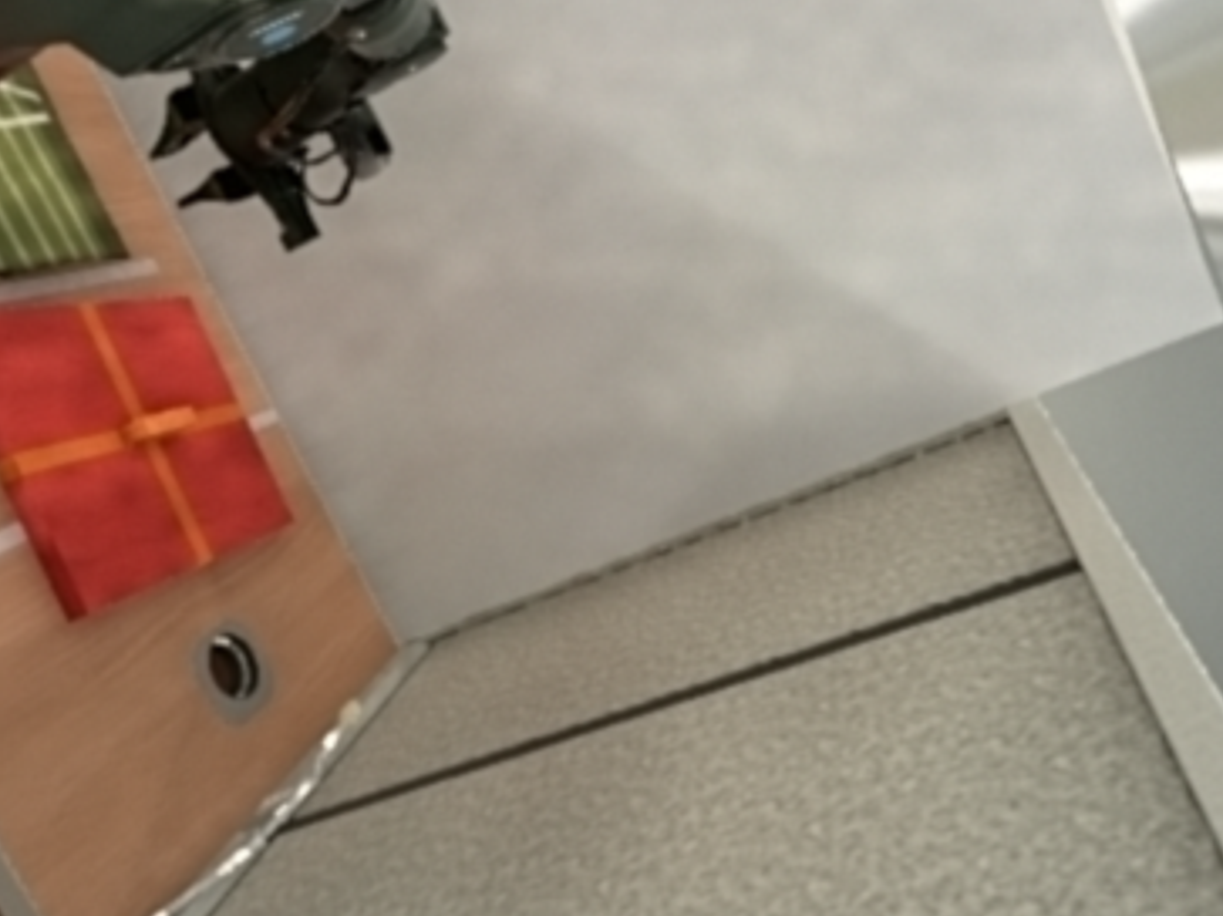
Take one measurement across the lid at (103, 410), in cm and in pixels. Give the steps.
True span: about 21.6 cm
Edges: (54, 304), (179, 572)
Span in the image = sqrt((179 - 54)^2 + (572 - 304)^2) = 296 px
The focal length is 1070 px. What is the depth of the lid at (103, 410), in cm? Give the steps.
Distance from the camera = focal length * true span / span in the image = 1070 * 21.6 / 296 = 78.1 cm
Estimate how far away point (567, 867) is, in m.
0.539
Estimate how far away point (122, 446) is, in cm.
79.1
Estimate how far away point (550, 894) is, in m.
0.522
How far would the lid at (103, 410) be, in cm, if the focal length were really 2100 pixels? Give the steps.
Distance from the camera = focal length * true span / span in the image = 2100 * 21.6 / 296 = 153.2 cm
